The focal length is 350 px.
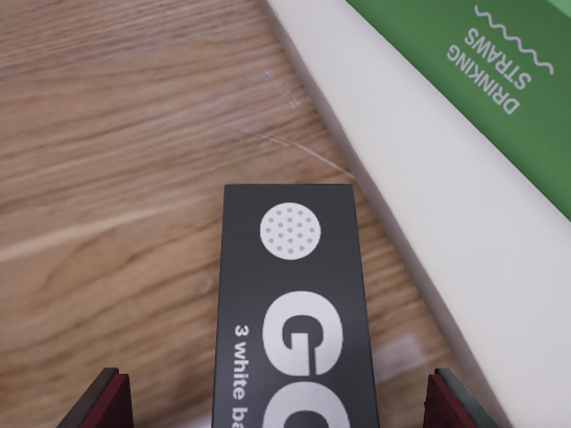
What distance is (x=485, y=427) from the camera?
70mm

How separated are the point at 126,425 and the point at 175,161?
0.349ft

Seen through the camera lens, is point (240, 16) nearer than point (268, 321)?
No

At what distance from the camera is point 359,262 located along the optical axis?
10.1 cm

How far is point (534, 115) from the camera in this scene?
5.12 inches

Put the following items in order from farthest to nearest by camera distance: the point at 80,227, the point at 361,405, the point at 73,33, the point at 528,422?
the point at 73,33 > the point at 80,227 > the point at 528,422 > the point at 361,405

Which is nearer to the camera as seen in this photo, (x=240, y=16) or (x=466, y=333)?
(x=466, y=333)

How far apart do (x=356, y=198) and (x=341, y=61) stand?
0.221 ft

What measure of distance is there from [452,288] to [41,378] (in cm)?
14.9

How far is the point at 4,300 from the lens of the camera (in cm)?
13.0

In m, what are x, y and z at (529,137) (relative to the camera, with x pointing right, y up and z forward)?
(0.092, 0.029, 0.135)

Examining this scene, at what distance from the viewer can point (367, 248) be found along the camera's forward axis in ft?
0.47

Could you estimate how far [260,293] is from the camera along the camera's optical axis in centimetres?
9.7

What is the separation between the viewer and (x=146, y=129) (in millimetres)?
163

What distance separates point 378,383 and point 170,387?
2.89 inches

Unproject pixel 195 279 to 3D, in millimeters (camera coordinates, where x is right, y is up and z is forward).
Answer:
(-36, -26, 137)

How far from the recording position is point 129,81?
0.17m
